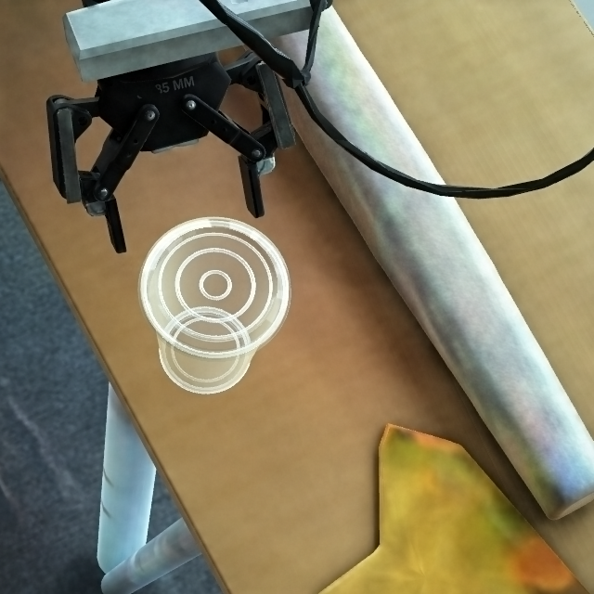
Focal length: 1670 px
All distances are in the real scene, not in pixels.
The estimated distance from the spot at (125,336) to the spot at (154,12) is 30.5 cm.
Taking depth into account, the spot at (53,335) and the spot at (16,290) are 7.0 cm apart.
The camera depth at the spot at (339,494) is 113.6 cm.
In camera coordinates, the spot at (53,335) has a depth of 189.3 cm.
